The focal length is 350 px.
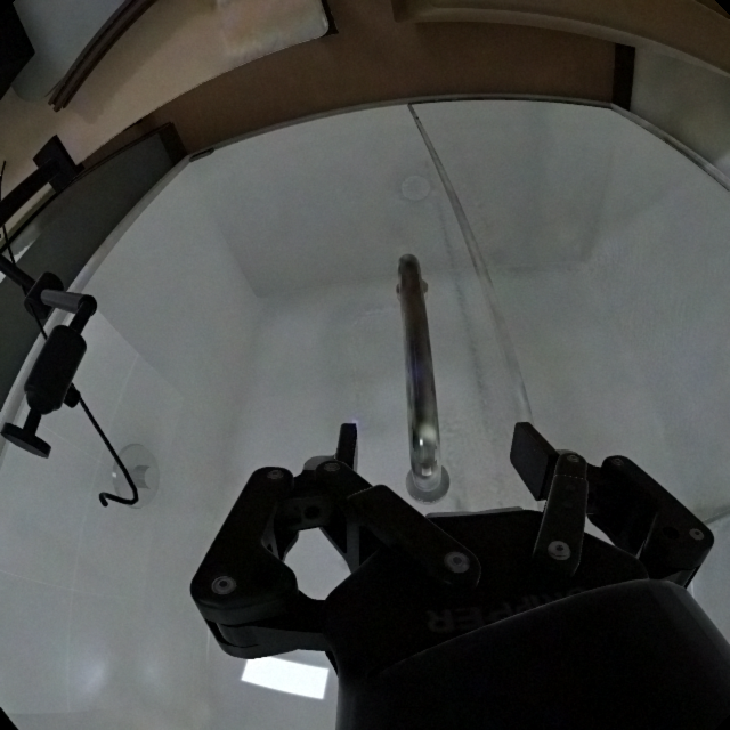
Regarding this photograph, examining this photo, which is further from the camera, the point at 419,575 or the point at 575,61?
the point at 575,61

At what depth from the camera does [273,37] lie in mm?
261

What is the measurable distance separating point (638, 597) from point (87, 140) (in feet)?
2.126

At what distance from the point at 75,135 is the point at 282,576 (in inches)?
24.32

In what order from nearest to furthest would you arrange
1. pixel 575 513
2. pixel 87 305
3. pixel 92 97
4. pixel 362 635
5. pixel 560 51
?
pixel 362 635
pixel 575 513
pixel 87 305
pixel 92 97
pixel 560 51

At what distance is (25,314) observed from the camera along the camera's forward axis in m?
0.459

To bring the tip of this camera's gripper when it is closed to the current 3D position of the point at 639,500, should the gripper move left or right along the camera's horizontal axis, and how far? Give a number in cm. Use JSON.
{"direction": "right", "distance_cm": 5.8}

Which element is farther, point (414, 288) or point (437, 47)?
point (437, 47)

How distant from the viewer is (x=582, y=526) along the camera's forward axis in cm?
7.1

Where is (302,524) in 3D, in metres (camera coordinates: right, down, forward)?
(-0.021, 0.054, 0.108)

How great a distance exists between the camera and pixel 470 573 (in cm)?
6.2

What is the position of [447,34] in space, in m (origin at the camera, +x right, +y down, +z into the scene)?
(0.249, -0.993, 0.691)

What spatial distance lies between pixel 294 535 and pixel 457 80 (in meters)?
1.235

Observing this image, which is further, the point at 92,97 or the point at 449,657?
the point at 92,97

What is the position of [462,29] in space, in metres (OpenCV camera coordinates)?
(0.293, -1.009, 0.669)

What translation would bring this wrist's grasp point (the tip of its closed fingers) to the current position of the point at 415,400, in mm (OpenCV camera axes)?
(0, -9, 64)

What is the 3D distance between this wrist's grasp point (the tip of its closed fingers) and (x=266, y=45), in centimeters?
43.9

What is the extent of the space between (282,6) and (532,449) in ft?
1.548

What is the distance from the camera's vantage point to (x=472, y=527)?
0.084 metres

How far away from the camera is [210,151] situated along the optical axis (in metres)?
0.968

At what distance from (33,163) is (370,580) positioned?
0.721 metres

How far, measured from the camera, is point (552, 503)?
0.082m

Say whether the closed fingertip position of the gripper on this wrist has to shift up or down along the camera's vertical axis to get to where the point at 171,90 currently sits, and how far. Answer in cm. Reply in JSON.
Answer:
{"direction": "up", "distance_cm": 38.2}

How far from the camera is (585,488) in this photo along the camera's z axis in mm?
85

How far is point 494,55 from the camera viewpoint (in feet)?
2.386

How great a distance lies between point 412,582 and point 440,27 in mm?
1236

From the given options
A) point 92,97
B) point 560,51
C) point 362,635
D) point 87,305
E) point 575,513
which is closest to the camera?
point 362,635
